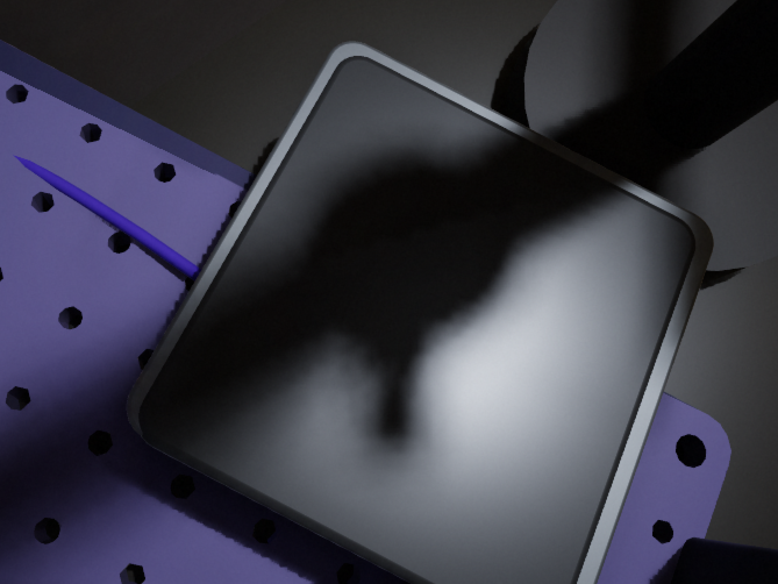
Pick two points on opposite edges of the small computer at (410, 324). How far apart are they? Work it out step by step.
Actual size ≈ 11.5 cm
Opposite edges: (225, 229), (644, 445)
Apparent size = √((644 - 225)² + (445 - 229)²) = 471 px
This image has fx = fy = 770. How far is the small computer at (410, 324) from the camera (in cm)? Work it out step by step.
Depth = focal length · actual size / apparent size = 770 · 11.5 / 471 = 18.8 cm
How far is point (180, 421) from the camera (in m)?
0.175
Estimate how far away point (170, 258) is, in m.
0.220
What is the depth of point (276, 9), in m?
0.267
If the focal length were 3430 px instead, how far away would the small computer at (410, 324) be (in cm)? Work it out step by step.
Depth = focal length · actual size / apparent size = 3430 · 11.5 / 471 = 83.7 cm
